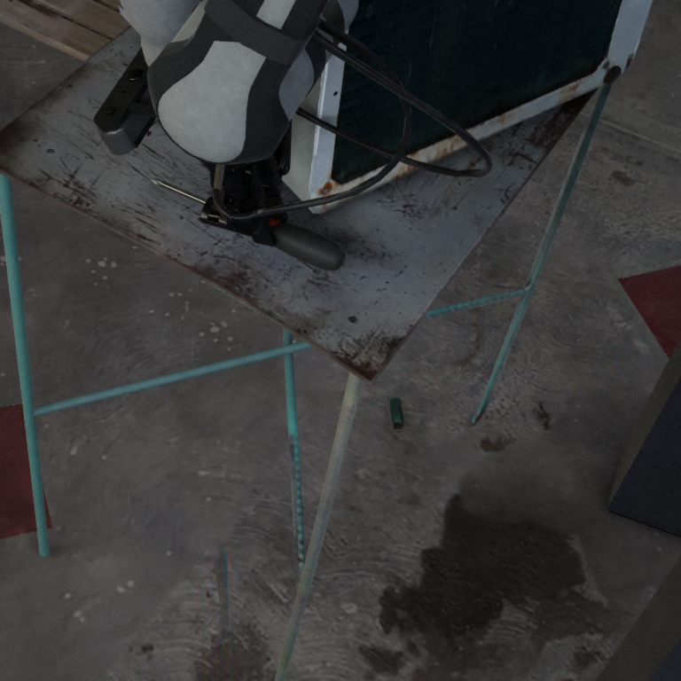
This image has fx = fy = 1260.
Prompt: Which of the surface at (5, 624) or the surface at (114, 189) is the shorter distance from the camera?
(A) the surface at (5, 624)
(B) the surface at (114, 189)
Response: (B)

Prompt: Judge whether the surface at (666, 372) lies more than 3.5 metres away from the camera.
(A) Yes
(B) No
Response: (B)

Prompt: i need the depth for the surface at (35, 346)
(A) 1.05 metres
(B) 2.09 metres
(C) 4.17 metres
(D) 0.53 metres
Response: (B)

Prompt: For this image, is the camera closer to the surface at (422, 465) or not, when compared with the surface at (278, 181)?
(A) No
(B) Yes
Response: (A)

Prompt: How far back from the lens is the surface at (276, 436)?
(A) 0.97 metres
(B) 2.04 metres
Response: (B)

